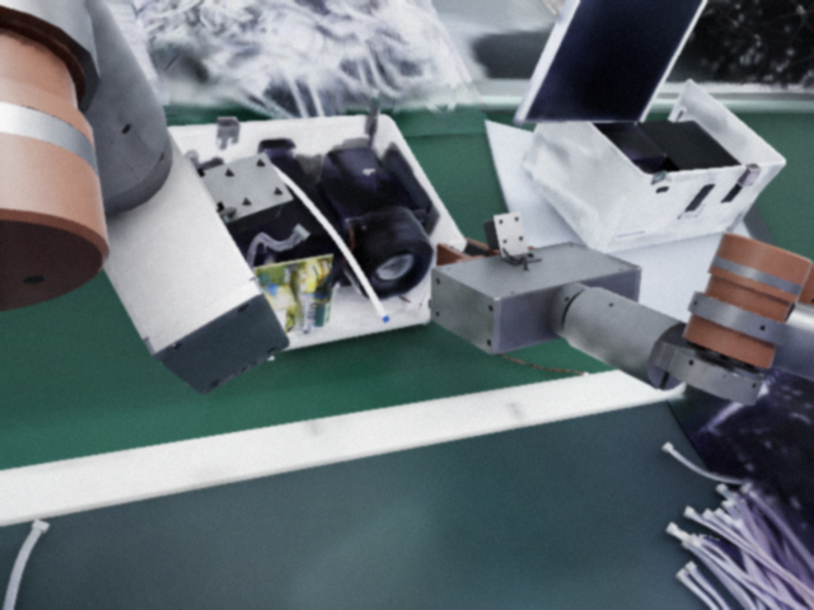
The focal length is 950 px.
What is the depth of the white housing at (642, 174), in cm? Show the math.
Physical size ≈ 26.1 cm
Edge pixels: (550, 202), (762, 140)
Size in pixels = √((762 − 550)² + (202 − 140)²) = 221 px
Depth = focal length × physical size / size in pixels = 950 × 26.1 / 221 = 112.2 cm
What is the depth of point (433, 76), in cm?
115.2
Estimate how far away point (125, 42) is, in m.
0.277
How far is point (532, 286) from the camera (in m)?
0.694
